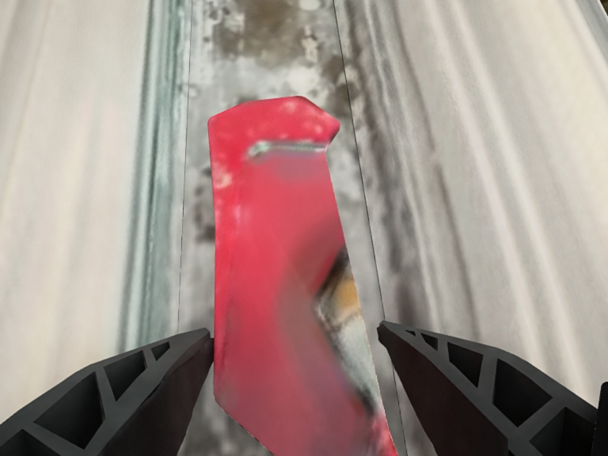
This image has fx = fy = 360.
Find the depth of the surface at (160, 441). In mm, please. Somewhere near 75 mm.
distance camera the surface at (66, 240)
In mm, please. Roughly 146 mm from the viewpoint.
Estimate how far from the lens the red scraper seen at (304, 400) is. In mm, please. The red scraper seen at (304, 400) sits about 111 mm away.
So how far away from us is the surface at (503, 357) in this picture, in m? Approximately 0.084 m.
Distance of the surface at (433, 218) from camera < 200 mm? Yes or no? Yes
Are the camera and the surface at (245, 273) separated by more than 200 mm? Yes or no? No
